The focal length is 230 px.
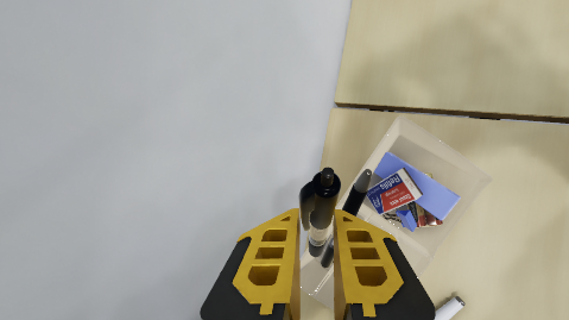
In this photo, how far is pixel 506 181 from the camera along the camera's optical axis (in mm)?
184

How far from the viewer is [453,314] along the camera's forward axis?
0.604 feet

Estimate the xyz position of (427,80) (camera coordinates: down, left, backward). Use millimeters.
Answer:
(-83, -154, -227)

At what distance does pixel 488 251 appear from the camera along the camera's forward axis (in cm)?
18.4

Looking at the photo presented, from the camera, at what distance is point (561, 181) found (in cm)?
16.6

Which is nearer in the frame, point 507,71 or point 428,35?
point 507,71

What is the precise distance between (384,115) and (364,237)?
178 millimetres

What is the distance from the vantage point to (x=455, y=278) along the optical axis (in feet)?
0.636

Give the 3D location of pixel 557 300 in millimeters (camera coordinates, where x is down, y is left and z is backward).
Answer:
(117, -229, -158)

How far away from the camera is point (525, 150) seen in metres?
0.180

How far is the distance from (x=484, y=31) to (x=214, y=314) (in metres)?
0.312

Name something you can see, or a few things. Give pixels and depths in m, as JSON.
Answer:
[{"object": "blue binder clip", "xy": [405, 219], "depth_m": 0.195}, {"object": "black pen", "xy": [323, 184], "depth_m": 0.085}, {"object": "blue eraser", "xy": [438, 195], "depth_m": 0.179}]

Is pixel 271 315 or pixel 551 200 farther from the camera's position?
pixel 551 200

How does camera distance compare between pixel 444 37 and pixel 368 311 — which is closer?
pixel 368 311

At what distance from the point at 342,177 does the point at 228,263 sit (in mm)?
190

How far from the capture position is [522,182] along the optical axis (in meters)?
0.179

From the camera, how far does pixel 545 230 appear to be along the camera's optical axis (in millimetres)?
167

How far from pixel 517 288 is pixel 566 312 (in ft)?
0.114
